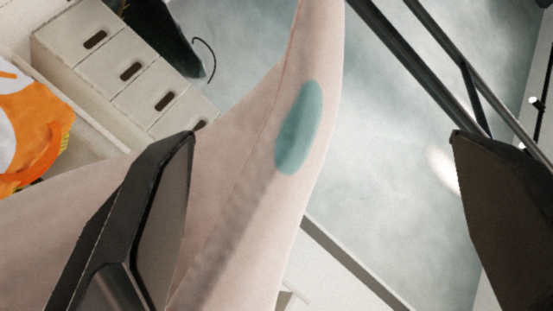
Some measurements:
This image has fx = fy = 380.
Question: Say which is nearer to the lens: pixel (85,239) or the clothes rack seen at (463,116). Reply in plain English.
Answer: The nearer one is pixel (85,239).

Question: Compute the depth of pixel (333,86) in camera coordinates. Reply in plain English.
Answer: Around 14 centimeters.

Question: what's the gap in depth from pixel (238,120) to pixel (190,129)
Reply in plain English.
Answer: 123 centimeters.

